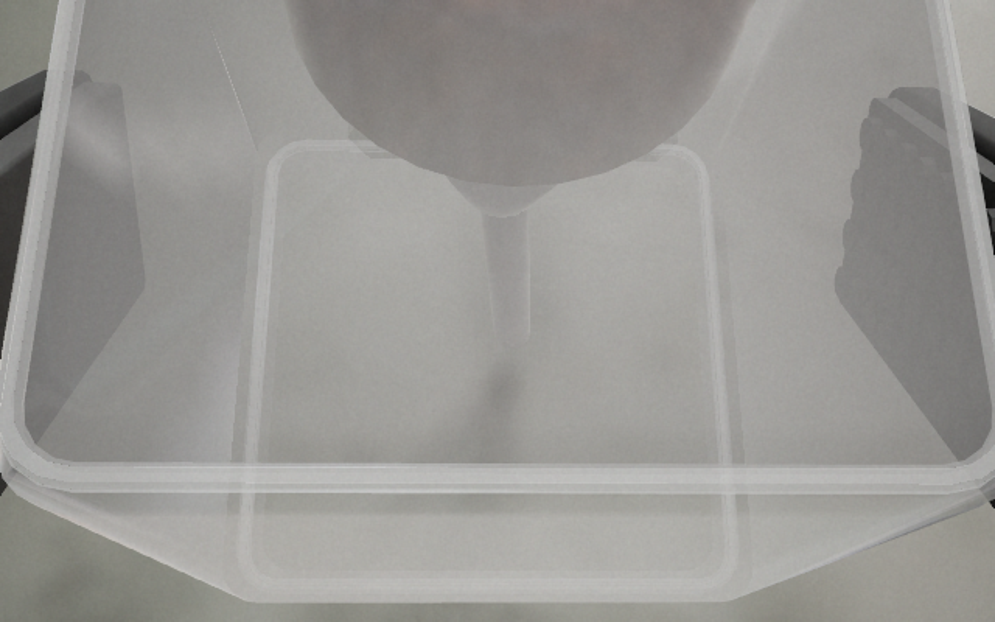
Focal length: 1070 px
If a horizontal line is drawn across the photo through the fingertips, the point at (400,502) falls below it.
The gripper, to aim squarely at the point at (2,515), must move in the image down.
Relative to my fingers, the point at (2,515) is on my left.
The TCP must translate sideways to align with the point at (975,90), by 7.2 cm right.
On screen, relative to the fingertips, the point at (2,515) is lower.
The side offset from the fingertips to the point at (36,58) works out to 6.5 cm left.
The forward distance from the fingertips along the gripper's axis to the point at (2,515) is 0.6 cm.
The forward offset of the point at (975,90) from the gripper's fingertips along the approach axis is 5.0 cm.
